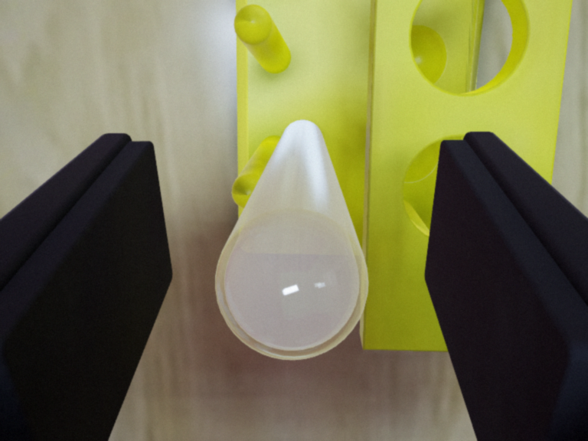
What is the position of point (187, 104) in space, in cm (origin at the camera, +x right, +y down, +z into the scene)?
(-3.9, -4.3, 19.7)

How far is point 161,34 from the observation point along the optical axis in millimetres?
191

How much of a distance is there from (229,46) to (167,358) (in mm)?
127

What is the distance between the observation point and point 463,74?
0.594 ft

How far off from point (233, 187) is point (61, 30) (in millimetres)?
116

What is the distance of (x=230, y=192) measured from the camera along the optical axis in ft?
0.669

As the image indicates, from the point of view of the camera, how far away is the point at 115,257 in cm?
5.8

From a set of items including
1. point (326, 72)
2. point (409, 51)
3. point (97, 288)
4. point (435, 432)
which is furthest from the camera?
point (435, 432)

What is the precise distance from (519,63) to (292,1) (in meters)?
0.093

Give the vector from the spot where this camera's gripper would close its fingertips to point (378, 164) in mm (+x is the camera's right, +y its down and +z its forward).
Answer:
(17, -11, 36)

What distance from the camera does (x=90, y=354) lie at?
0.051 metres

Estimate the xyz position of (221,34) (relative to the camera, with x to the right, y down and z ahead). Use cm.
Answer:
(-2.6, -6.6, 19.1)

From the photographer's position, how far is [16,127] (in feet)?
0.659

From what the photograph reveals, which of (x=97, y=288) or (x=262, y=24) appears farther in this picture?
(x=262, y=24)

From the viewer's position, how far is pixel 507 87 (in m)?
0.108

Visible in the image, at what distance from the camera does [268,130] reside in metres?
0.188

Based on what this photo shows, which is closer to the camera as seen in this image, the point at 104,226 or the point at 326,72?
the point at 104,226

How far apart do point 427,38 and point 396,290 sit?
0.332 ft

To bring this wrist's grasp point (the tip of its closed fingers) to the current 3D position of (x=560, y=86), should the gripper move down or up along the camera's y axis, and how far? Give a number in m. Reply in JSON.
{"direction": "up", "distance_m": 0.026}

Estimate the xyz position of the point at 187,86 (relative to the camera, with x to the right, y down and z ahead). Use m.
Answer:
(-0.039, -0.049, 0.195)

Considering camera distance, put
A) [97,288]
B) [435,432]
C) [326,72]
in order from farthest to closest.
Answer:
[435,432] → [326,72] → [97,288]

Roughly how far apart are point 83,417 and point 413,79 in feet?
0.286

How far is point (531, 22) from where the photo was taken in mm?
105

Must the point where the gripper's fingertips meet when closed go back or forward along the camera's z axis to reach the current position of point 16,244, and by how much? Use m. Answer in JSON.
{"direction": "back", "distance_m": 0.030}

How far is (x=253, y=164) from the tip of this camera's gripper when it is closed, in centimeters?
6.1

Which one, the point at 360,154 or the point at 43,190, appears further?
the point at 360,154
